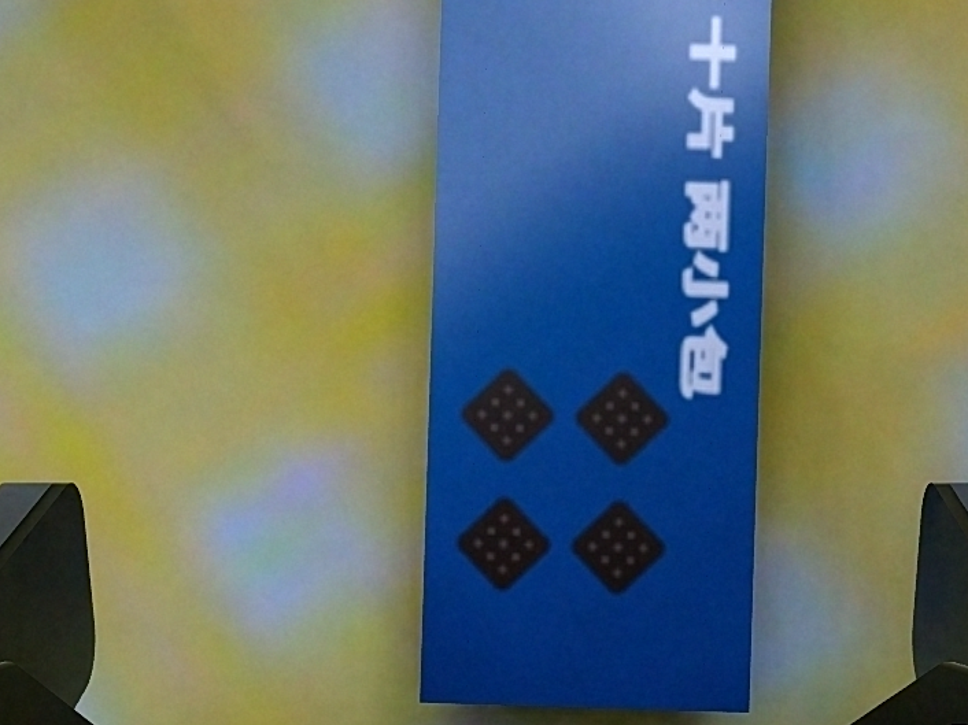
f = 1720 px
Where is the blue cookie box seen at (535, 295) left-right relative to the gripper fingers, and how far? 0.1 in to the right to line up with the blue cookie box seen at (535, 295).
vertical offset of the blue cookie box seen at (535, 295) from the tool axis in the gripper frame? For the arm to point straight at the blue cookie box seen at (535, 295), its up/down shift in the end effector's frame is 0.5 in up.
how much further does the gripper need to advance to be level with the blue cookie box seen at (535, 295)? Still 2.6 in.
